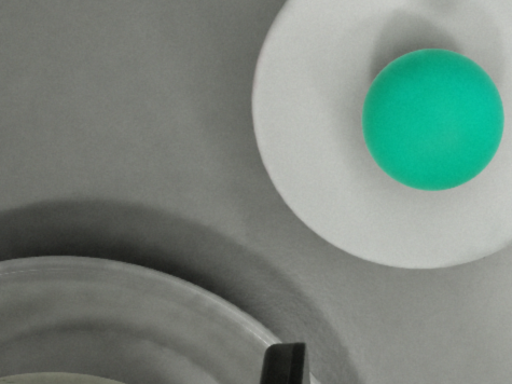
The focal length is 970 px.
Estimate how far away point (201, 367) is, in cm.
38.5
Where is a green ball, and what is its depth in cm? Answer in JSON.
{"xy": [429, 97], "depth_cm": 25.3}
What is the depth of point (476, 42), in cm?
28.7
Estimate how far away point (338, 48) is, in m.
0.287
